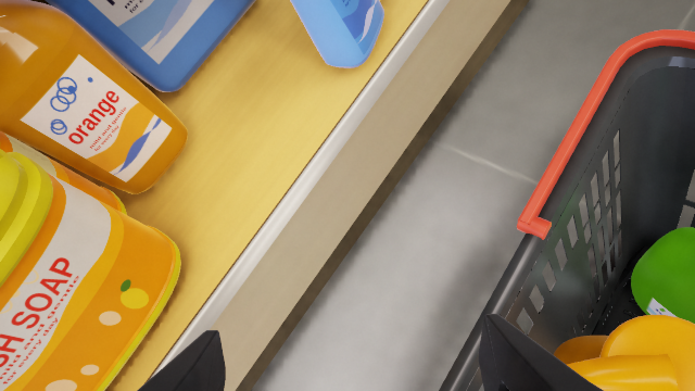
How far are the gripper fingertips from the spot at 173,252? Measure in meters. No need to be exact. About 0.27 m straight-line.
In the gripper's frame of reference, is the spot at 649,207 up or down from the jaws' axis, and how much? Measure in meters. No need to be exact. It's 0.09 m down in the gripper's frame.
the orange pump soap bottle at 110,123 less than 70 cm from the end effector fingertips Yes
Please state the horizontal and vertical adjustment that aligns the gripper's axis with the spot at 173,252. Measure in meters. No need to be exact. Move the gripper 0.12 m left and 0.12 m down.
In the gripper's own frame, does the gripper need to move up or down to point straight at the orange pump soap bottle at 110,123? It's down in the gripper's frame.
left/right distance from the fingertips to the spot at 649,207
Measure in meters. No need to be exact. Just about 0.22 m right.
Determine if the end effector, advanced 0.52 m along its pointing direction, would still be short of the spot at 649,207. No
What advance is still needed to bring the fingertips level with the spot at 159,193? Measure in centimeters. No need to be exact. 28 cm more.
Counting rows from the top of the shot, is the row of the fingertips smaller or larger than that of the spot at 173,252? The row number is larger for the fingertips.
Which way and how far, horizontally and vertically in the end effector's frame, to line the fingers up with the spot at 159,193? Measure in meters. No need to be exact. You'd move 0.15 m left and 0.11 m down.
